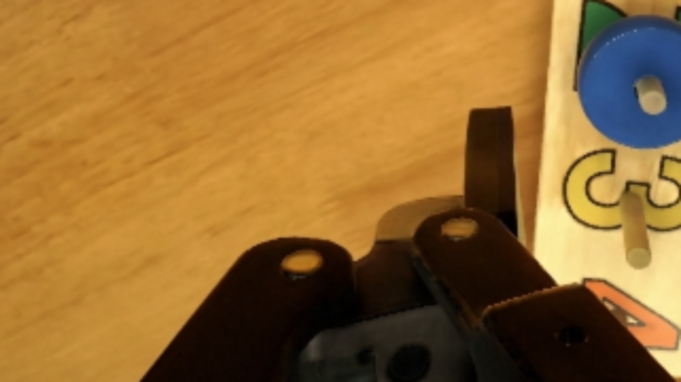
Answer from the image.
Distance from the claw tips to pixel (132, 88) is estimated at 193 mm.
In the pointing direction, the distance still to close between the jaws and the blue ring is 99 mm.
